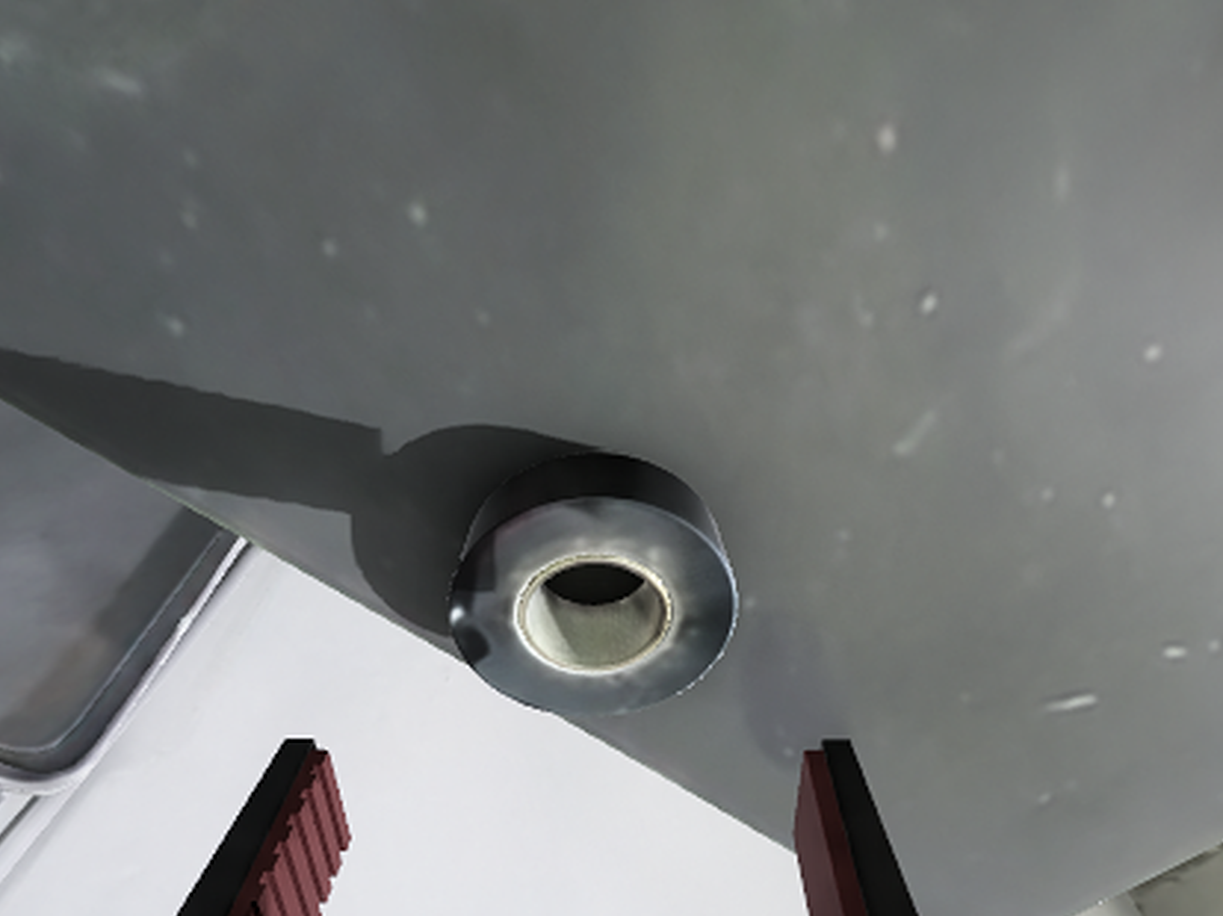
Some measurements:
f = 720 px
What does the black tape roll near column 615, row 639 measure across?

6.1 cm

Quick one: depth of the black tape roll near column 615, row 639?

17.2 cm

